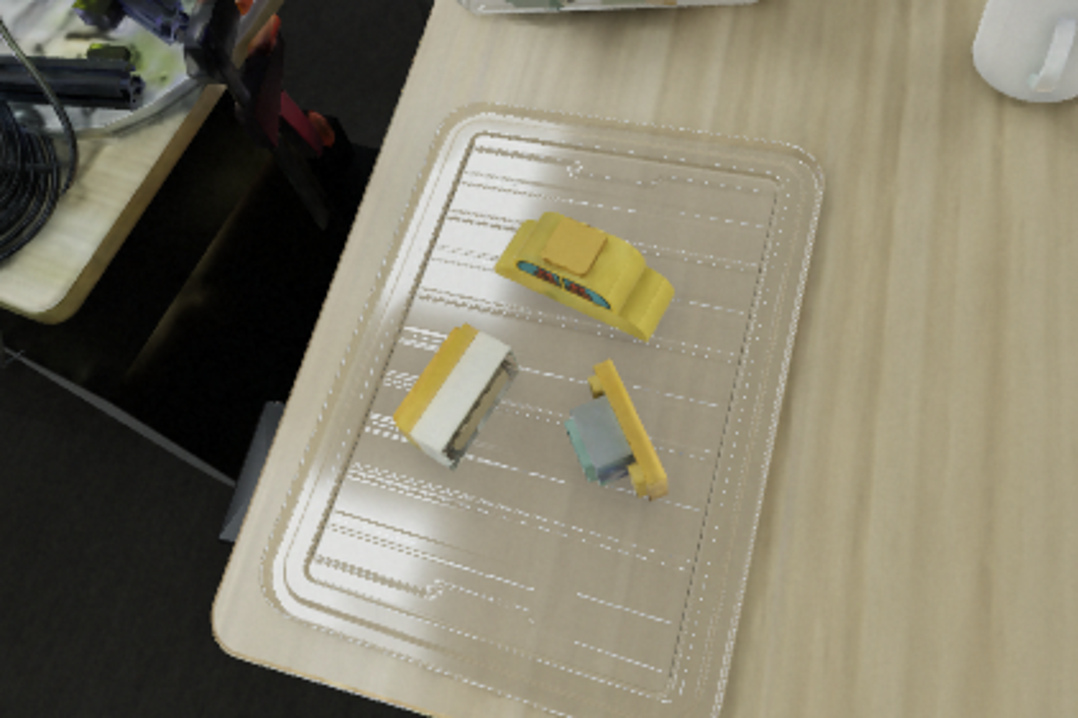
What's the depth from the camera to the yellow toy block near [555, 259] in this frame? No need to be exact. Estimated at 47 centimeters.
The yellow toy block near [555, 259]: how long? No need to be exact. Roughly 9 centimeters.
